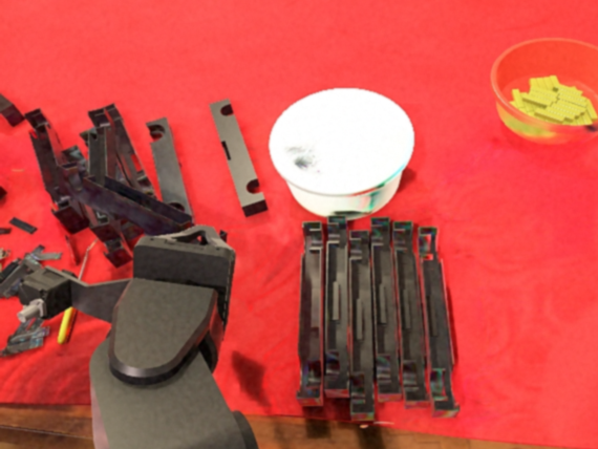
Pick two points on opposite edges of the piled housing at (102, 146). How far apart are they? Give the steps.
Real size ≈ 3.3 cm
Edge pixels: (88, 146), (116, 146)
Size in pixels = 116 - 88 = 28 px
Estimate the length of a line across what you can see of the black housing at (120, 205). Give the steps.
Real size ≈ 3.6 cm
Edge pixels: (114, 219), (130, 185)
Size in pixels = √((130 - 114)² + (219 - 185)²) = 38 px
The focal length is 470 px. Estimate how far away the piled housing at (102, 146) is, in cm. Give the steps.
Depth = focal length · real size / size in pixels = 470 · 3.3 / 28 = 55.4 cm
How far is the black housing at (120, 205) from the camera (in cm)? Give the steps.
Depth = focal length · real size / size in pixels = 470 · 3.6 / 38 = 44.5 cm
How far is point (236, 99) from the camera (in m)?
0.681
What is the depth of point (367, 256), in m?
0.521
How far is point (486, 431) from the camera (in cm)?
41.8
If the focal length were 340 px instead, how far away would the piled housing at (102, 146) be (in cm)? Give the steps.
Depth = focal length · real size / size in pixels = 340 · 3.3 / 28 = 40.1 cm
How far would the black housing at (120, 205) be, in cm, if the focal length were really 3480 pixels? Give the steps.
Depth = focal length · real size / size in pixels = 3480 · 3.6 / 38 = 329.7 cm
